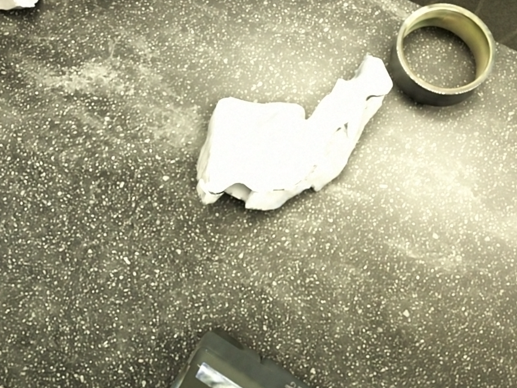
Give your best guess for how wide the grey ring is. It's about 8.7 centimeters across.
